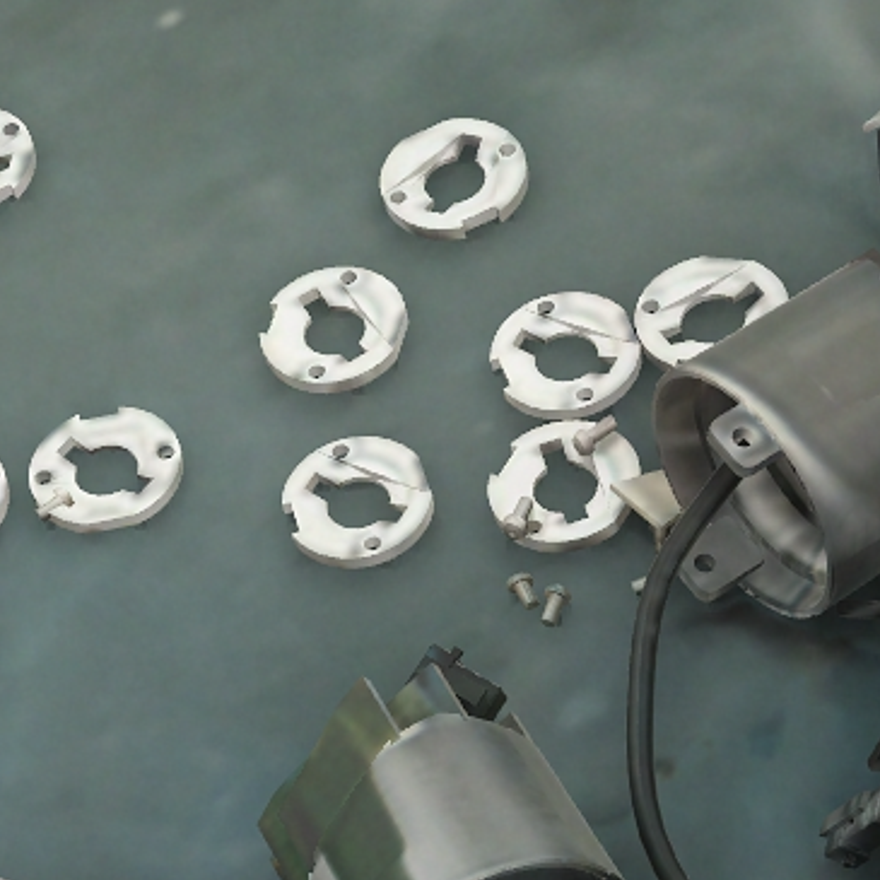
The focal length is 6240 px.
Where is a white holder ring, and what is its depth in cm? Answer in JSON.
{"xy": [514, 502], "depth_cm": 100.6}
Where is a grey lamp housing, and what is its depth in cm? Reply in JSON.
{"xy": [423, 804], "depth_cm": 91.8}
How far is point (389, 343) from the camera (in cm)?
103.4
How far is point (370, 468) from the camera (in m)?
1.017
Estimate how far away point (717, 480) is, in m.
0.966
